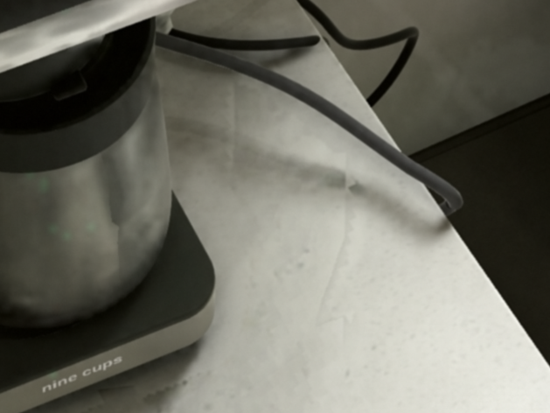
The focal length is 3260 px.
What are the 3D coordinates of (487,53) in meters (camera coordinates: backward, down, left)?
(-2.214, -0.104, -0.144)

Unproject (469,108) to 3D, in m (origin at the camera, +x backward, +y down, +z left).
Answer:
(-2.260, -0.068, -0.135)

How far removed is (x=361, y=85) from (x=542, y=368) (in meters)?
0.499

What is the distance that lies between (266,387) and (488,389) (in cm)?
11.5

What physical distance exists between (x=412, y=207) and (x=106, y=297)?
0.651ft

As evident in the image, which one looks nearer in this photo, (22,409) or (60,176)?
(60,176)

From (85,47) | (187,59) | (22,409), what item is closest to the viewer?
(85,47)

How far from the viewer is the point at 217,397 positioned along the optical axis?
1683 millimetres

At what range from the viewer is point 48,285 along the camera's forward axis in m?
1.612

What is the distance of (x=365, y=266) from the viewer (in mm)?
1731

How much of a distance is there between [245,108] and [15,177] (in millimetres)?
268

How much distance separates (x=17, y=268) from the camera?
1599 mm

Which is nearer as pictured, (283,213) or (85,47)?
(85,47)

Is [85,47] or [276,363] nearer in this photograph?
[85,47]

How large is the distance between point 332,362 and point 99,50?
249mm

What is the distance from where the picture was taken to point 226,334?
1.704m

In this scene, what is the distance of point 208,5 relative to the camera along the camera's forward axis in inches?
71.86

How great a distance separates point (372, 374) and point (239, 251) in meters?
0.102

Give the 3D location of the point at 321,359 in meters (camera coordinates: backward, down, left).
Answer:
(-1.698, 0.080, -0.024)

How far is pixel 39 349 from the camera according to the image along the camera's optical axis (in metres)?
1.648

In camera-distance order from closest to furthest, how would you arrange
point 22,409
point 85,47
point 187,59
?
point 85,47
point 22,409
point 187,59

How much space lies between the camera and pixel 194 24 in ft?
5.964

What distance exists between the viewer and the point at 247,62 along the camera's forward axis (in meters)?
1.756
